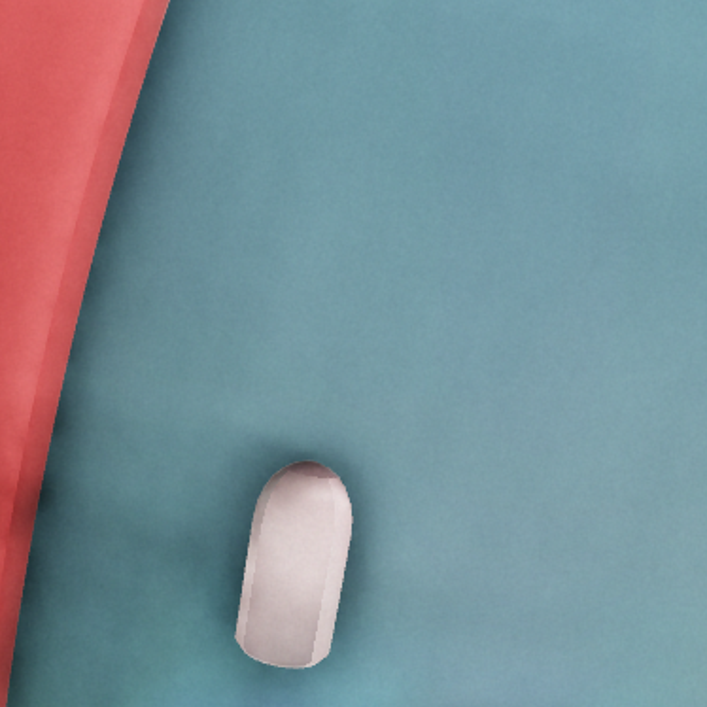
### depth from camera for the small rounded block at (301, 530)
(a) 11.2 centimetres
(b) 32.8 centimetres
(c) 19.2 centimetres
(a)

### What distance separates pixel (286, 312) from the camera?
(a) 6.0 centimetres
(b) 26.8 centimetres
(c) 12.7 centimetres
(c)

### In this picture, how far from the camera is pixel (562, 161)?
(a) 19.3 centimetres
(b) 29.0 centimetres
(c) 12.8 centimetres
(c)

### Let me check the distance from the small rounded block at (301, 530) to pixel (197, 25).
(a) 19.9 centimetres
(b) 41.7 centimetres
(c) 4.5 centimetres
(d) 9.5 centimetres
(d)

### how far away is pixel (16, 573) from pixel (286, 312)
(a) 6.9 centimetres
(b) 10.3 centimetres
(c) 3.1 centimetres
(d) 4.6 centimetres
(a)

